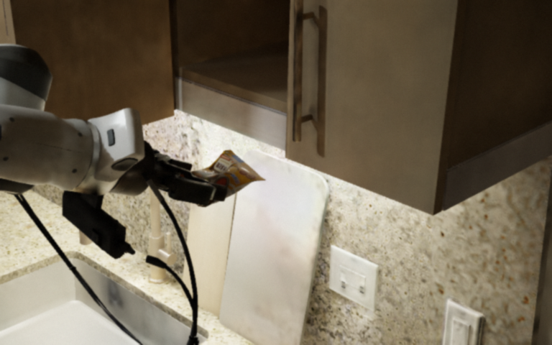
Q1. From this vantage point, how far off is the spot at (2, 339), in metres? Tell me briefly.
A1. The spot at (2, 339) has a depth from the camera of 2.16m.

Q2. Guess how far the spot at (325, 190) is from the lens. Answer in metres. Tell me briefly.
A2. The range from the camera to the spot at (325, 190) is 1.69m.

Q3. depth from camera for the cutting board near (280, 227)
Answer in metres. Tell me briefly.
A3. The cutting board near (280, 227) sits 1.79m from the camera.

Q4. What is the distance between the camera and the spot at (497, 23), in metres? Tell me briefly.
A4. From where the picture was taken, the spot at (497, 23) is about 1.11m away.

